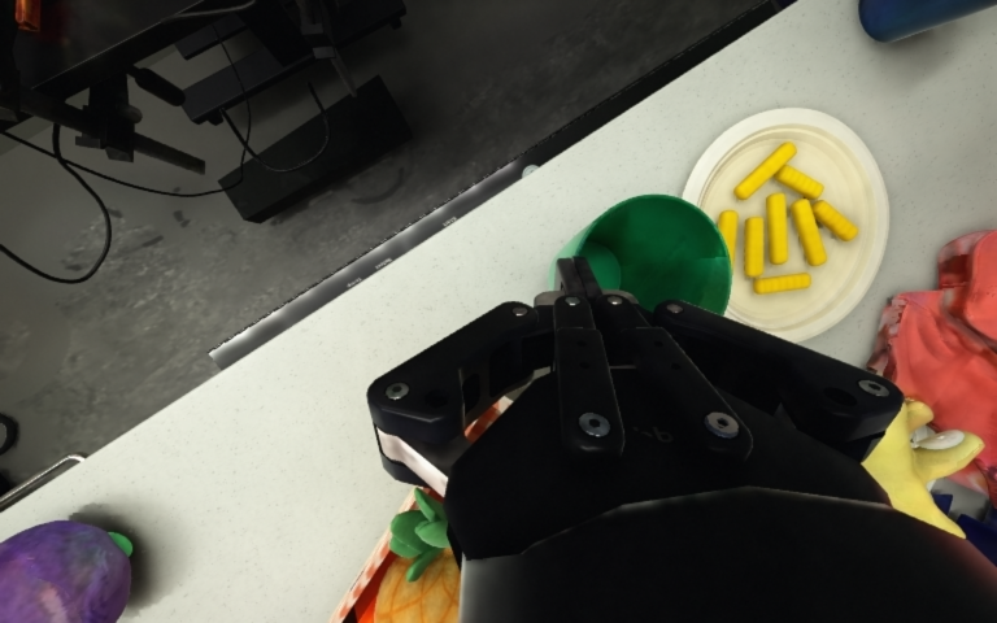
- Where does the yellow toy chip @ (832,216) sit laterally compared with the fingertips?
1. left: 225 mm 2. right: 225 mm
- 2
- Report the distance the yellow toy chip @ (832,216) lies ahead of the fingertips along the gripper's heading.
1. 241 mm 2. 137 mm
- 2
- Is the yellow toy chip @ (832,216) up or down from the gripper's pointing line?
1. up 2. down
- 2
